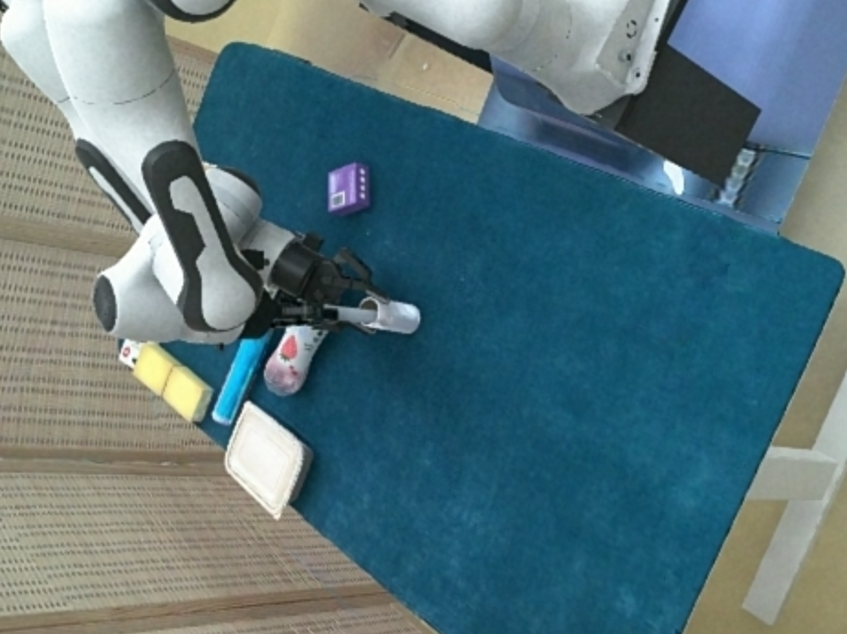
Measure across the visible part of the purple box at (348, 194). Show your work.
Physical size ≈ 8.2 cm
Endpoints: (348, 165), (348, 213)
Size in the image = 213 - 165 = 48 px
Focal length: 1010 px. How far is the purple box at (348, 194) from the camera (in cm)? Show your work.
Distance from the camera = focal length · physical size / size in the image = 1010 · 8.2 / 48 = 172.5 cm
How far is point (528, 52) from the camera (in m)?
1.279
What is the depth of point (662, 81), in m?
1.445
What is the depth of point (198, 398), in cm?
188.2
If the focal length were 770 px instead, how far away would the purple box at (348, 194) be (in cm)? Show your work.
Distance from the camera = focal length · physical size / size in the image = 770 · 8.2 / 48 = 131.5 cm
